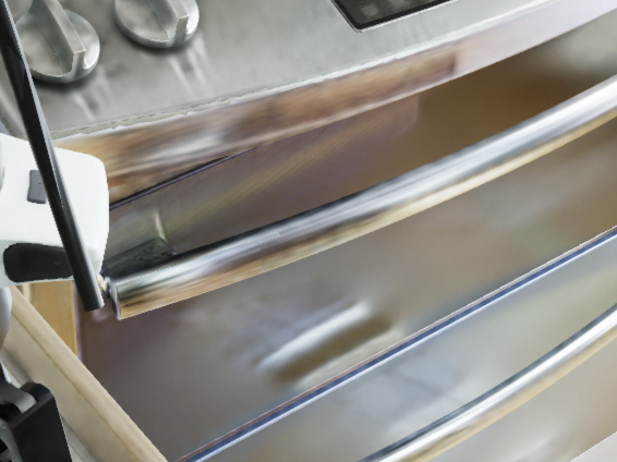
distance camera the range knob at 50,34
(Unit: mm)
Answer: 866mm
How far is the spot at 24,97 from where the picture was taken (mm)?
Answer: 328mm
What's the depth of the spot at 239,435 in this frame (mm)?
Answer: 1190mm
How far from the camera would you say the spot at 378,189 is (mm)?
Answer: 1029mm
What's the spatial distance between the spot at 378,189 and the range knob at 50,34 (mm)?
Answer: 269mm
